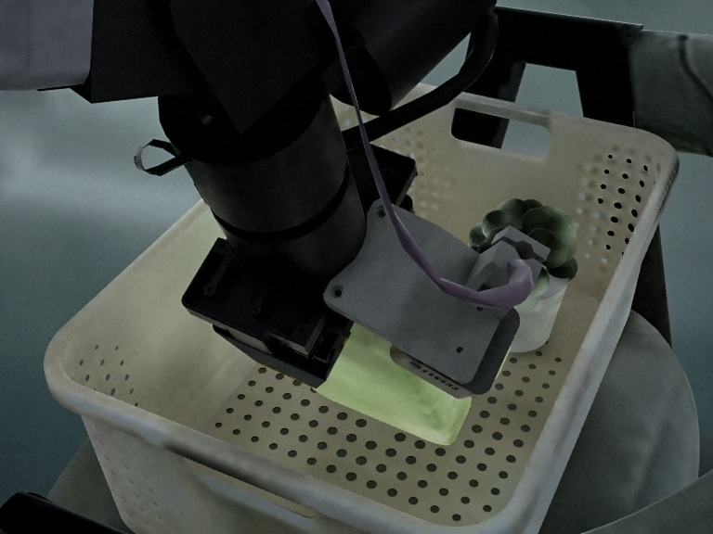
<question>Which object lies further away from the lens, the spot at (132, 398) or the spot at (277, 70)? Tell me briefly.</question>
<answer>The spot at (132, 398).</answer>
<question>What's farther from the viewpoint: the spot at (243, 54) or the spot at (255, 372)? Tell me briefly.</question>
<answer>The spot at (255, 372) is farther.</answer>
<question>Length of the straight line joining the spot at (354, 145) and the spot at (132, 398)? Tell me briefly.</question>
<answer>Roughly 27.4 centimeters.</answer>
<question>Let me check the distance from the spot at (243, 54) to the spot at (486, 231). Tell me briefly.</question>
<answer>approx 38.8 centimeters</answer>
